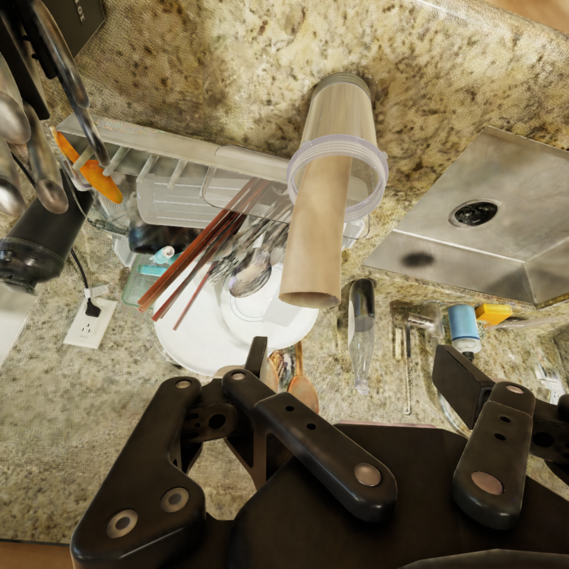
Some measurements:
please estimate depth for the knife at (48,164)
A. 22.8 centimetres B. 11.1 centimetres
A
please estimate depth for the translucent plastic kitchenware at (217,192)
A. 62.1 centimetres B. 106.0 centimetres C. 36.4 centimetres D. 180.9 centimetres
C
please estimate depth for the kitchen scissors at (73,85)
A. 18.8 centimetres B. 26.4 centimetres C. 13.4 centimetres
A
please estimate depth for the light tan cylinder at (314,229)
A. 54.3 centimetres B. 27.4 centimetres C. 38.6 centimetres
B
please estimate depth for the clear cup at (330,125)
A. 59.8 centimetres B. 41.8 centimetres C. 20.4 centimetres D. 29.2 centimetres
D
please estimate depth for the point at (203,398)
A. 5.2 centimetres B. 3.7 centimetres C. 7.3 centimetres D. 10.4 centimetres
D
